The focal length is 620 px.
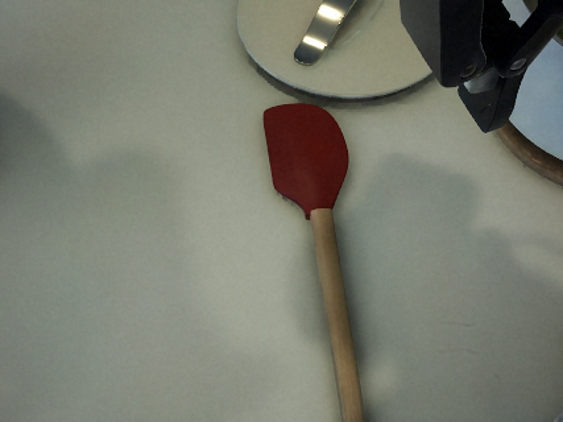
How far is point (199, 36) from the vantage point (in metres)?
0.576

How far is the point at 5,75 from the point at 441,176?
1.276 ft

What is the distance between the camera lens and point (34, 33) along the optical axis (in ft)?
1.915

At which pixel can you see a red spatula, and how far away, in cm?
(297, 145), 48.8 cm

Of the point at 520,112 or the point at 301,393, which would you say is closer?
the point at 301,393

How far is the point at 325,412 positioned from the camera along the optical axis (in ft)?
1.299

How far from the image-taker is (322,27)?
1.746 feet

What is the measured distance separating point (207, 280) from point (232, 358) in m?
0.061

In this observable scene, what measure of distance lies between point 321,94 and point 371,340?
0.211 metres

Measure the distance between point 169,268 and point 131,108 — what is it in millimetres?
159

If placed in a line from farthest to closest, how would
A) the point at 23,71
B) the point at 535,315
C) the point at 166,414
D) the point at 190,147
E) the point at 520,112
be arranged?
the point at 23,71, the point at 190,147, the point at 520,112, the point at 535,315, the point at 166,414

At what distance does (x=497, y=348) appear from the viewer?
0.413m

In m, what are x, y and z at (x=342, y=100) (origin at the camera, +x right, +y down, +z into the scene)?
(0.052, -0.094, 0.527)

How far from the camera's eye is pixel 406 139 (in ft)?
1.664

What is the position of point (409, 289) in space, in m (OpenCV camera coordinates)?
(0.091, 0.056, 0.438)

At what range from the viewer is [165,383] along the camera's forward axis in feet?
1.343

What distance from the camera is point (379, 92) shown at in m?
0.512

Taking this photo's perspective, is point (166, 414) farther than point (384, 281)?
No
